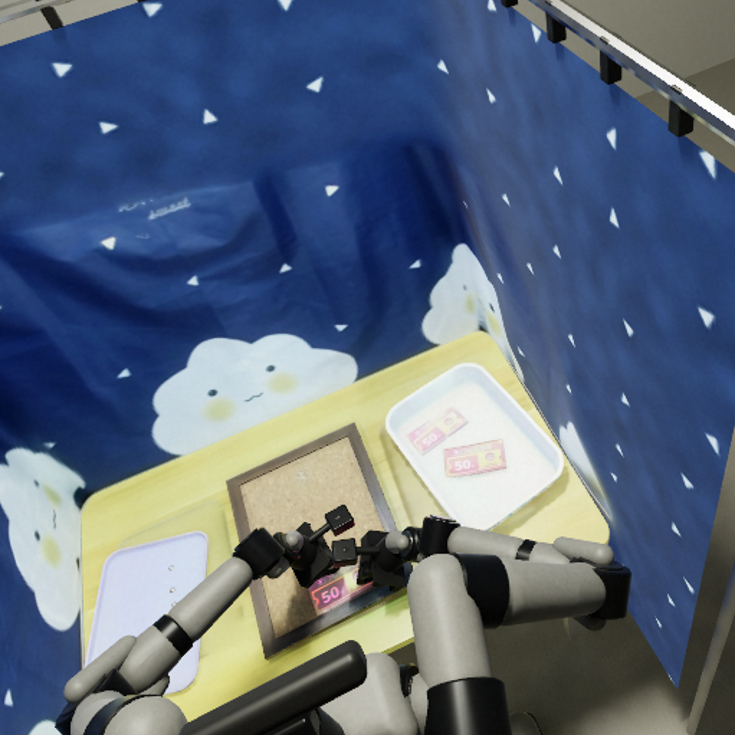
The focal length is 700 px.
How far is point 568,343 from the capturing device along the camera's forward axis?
1103mm

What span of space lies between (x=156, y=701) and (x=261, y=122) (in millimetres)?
865

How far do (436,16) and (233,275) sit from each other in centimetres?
65.4

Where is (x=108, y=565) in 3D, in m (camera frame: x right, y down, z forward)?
(-0.512, 0.395, 1.575)

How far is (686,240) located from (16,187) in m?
1.03

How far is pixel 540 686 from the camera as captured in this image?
187.5 cm

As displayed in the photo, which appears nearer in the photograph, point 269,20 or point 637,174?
point 637,174

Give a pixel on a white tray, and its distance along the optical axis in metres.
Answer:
(469,501), 1.429 metres

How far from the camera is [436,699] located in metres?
0.78

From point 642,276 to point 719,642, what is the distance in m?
0.79

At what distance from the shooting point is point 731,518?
197.5cm

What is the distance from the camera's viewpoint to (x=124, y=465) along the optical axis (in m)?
1.71

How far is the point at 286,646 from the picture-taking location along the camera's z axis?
1351 millimetres

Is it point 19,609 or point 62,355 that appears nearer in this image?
point 19,609

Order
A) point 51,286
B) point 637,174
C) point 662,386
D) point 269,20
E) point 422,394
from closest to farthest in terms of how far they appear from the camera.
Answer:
1. point 637,174
2. point 662,386
3. point 269,20
4. point 51,286
5. point 422,394

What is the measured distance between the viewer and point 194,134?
3.912 feet

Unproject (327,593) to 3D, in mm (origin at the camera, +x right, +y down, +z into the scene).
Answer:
(-62, 417, 1393)

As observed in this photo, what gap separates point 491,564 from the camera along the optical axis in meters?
0.88
